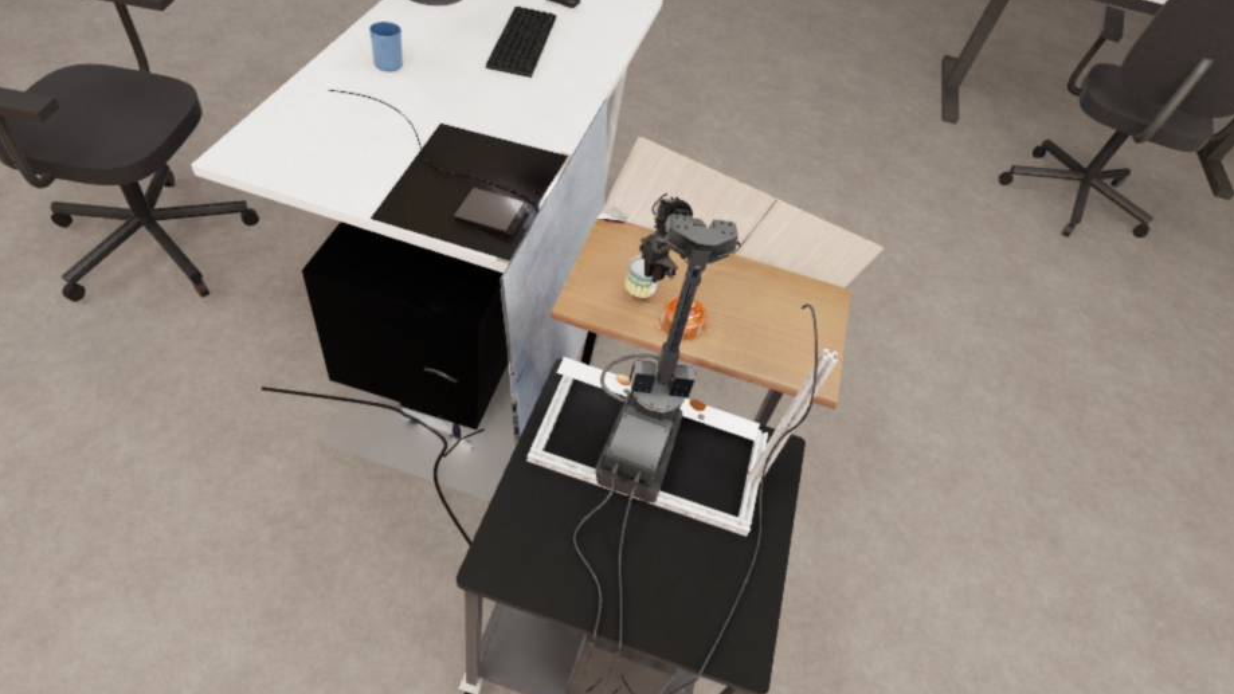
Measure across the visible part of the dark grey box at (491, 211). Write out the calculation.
Physical size ≈ 14.0 cm
Opposite edges: (464, 200), (522, 225)
Apparent size = √((522 − 464)² + (225 − 200)²) = 63 px
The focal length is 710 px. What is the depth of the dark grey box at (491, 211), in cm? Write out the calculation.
Distance = focal length × physical size / apparent size = 710 × 14.0 / 63 = 157.8 cm
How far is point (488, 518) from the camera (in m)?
1.207
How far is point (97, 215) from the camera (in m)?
2.324
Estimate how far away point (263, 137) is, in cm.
166.4
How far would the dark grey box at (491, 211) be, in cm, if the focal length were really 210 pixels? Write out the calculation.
Distance = focal length × physical size / apparent size = 210 × 14.0 / 63 = 46.7 cm
